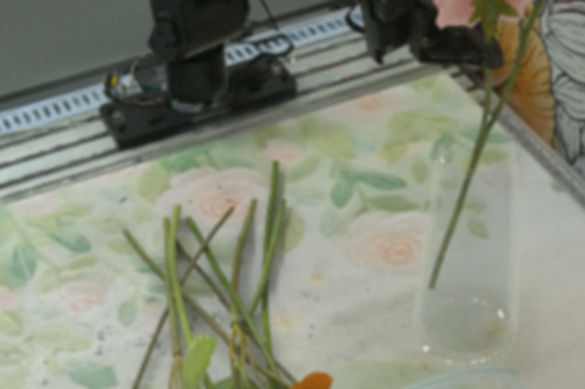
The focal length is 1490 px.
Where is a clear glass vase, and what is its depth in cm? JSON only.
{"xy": [461, 304], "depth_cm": 120.2}
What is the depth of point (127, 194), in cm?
144.7
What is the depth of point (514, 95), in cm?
156.9
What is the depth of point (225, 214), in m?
1.38
